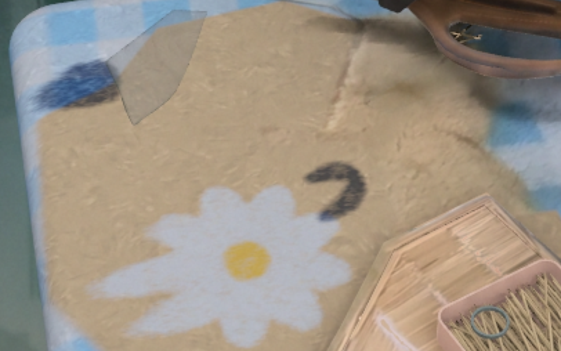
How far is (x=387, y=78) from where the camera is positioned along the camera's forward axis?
92.4cm

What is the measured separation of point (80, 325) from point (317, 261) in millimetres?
143

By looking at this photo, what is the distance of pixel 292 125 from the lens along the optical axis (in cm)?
89.8

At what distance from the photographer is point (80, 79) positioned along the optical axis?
0.938 metres

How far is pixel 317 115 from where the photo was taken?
2.963ft

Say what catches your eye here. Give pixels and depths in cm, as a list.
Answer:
- orange-handled scissors (455, 6): 90.0 cm
- clear flat sheet (167, 62): 93.6 cm

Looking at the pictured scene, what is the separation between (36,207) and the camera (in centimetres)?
86.9

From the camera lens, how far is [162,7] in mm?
985

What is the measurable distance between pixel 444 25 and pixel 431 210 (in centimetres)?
12.7

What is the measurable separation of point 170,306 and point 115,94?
0.186 m

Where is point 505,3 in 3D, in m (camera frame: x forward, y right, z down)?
(0.904, 0.146, -0.112)

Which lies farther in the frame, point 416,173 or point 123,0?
point 123,0

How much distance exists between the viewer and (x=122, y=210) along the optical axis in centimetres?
85.3

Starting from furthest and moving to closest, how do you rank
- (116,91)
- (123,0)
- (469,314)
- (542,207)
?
(123,0), (116,91), (542,207), (469,314)

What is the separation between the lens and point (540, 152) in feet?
2.857

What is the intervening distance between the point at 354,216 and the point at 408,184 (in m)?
0.042

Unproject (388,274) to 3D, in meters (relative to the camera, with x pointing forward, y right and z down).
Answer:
(0.801, 0.063, 0.057)

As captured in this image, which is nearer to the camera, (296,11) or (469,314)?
(469,314)
